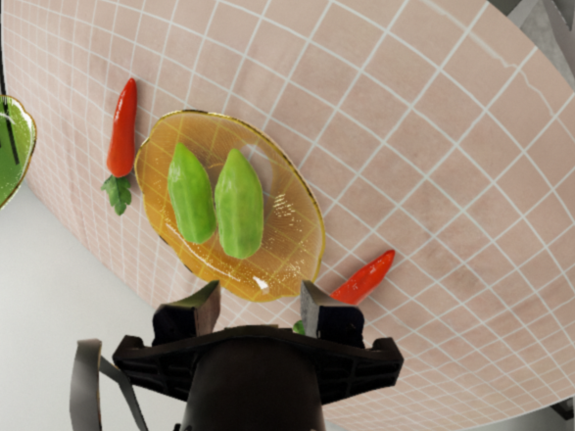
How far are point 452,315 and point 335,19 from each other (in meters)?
0.33

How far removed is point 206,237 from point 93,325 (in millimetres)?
496

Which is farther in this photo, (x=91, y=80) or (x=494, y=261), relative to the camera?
(x=91, y=80)

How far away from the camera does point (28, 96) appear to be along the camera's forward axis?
402 mm

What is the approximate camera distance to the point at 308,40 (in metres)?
0.20

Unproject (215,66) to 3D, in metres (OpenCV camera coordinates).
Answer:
(-0.065, -0.142, 0.243)

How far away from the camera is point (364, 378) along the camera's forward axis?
0.400ft

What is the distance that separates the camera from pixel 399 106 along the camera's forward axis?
0.21 meters

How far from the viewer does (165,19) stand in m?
0.23

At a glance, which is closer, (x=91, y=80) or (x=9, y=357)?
(x=91, y=80)

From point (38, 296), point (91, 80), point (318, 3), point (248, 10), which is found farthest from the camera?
point (38, 296)

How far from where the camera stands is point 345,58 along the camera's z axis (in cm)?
20.1

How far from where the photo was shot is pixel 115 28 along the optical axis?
254mm

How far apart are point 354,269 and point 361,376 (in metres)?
0.20

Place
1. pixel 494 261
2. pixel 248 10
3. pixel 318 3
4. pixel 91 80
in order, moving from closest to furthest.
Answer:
pixel 318 3 < pixel 248 10 < pixel 494 261 < pixel 91 80

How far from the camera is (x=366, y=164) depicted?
246 mm

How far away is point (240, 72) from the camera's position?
0.24m

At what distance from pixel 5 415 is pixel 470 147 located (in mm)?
929

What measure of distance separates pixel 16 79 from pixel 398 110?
0.75 meters

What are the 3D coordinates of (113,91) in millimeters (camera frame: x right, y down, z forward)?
(-227, -170, 311)

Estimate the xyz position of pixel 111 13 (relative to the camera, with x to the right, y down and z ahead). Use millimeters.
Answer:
(-204, -250, 242)

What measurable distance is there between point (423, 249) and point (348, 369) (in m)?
0.18
